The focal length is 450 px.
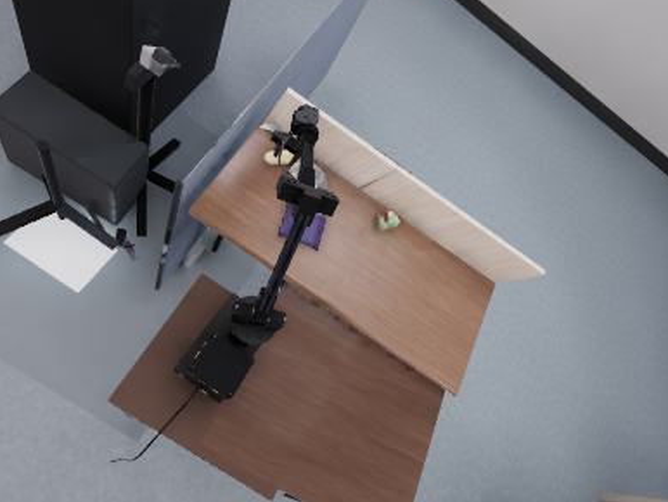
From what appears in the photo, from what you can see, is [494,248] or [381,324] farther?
[494,248]

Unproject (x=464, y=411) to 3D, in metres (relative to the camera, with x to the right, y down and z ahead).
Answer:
(0.574, 0.715, 1.991)

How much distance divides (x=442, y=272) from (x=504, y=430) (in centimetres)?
117.7

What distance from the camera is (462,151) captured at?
262.3 cm

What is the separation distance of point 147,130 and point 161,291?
57.6cm

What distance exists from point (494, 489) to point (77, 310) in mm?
1821

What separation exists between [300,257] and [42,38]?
3.897ft

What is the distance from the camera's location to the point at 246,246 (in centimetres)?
105.0

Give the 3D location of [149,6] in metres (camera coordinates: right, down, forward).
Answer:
(-0.522, -0.684, 1.280)

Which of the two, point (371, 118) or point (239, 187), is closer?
point (239, 187)

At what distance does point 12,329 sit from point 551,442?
2.286m

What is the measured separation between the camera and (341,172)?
4.048 feet

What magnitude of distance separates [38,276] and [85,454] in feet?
2.048

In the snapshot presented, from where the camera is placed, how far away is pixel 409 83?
2648 mm

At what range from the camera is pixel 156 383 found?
0.875 m

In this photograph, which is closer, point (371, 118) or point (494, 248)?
point (494, 248)

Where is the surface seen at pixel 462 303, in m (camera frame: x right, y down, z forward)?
(0.350, 0.150, 1.256)

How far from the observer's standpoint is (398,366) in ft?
3.686

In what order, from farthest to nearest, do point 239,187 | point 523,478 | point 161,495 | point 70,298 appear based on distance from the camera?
point 523,478, point 70,298, point 161,495, point 239,187

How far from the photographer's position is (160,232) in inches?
67.67

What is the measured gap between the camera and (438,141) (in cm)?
257.2

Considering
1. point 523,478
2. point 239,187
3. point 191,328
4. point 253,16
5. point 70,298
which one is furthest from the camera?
point 253,16

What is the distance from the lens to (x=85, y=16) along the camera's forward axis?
1.300m
